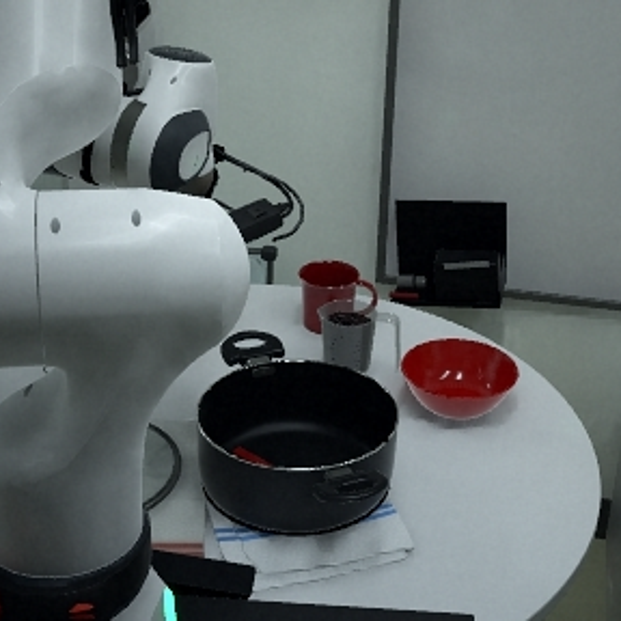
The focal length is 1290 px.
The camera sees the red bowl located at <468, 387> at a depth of 1.8 m.
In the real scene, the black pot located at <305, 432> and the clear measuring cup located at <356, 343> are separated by 0.2 m, point to point.
